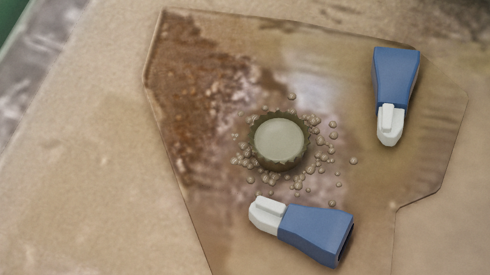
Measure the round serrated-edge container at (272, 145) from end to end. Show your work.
Actual size ≈ 3.1 cm
Opposite edges: (253, 153), (307, 126)
Size in the image = sqrt((307 - 253)^2 + (153 - 126)^2) = 60 px
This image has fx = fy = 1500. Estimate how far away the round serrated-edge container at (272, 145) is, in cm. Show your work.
Distance from the camera = focal length * actual size / size in the image = 1500 * 3.1 / 60 = 77.5 cm
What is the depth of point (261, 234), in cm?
73.3
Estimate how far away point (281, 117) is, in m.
0.750
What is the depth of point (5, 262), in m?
0.728
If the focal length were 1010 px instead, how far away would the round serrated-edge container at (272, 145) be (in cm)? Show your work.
Distance from the camera = focal length * actual size / size in the image = 1010 * 3.1 / 60 = 52.2 cm
